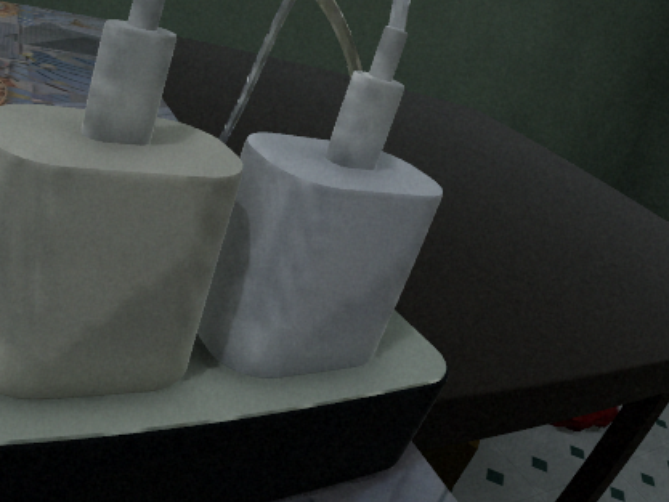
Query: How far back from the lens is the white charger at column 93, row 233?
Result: It's about 8.5 cm away.
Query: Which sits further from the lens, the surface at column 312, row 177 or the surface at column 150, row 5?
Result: The more distant is the surface at column 312, row 177.
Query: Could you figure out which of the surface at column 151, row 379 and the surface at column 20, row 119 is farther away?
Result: That would be the surface at column 151, row 379.
